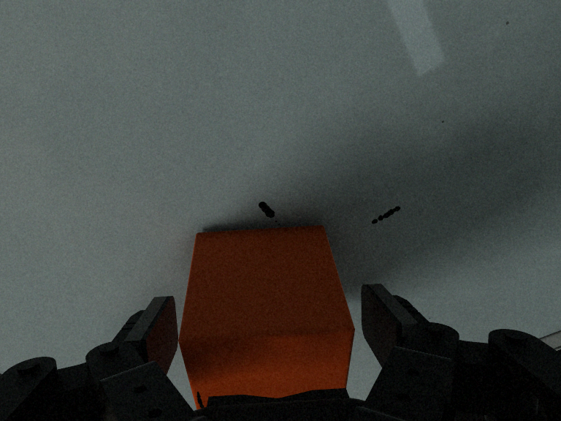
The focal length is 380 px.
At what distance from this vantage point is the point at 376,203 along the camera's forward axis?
0.145 metres

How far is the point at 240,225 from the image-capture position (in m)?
0.145

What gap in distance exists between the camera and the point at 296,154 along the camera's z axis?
13.0cm

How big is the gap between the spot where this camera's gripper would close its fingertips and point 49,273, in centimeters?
9.2

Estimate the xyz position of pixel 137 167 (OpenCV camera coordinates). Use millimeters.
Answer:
(-49, -15, 127)

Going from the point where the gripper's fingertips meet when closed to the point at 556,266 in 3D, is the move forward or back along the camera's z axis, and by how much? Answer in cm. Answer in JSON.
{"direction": "forward", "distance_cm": 2.2}

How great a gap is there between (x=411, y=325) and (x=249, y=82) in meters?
0.088

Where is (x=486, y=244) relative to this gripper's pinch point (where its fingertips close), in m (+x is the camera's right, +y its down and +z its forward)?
(0.091, -0.026, 0.011)

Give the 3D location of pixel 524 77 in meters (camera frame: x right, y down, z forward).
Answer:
(0.077, -0.042, 0.122)

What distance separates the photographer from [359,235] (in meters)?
0.153

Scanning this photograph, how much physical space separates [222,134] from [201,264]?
45 millimetres

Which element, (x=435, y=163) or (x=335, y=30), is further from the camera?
(x=435, y=163)

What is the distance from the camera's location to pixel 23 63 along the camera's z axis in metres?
0.106

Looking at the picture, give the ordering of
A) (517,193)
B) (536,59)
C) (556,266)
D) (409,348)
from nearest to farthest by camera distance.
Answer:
(409,348) < (536,59) < (517,193) < (556,266)

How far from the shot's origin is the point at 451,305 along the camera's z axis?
0.182m

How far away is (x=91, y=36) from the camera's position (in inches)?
4.08

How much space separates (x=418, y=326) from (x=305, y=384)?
0.040m

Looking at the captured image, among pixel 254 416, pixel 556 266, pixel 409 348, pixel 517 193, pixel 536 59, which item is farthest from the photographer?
pixel 556 266

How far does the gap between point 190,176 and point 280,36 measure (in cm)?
5.5

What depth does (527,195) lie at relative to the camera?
0.488 feet

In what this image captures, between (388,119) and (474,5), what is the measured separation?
3.8 cm

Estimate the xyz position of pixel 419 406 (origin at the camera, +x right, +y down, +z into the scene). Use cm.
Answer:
(2.5, 3.5, 6.9)

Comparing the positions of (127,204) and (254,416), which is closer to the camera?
(254,416)

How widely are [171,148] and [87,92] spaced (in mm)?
30

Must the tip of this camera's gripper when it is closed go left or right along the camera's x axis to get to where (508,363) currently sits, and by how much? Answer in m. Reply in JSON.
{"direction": "right", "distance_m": 0.060}

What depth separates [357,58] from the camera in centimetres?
11.4

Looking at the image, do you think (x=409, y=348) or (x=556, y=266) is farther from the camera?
(x=556, y=266)
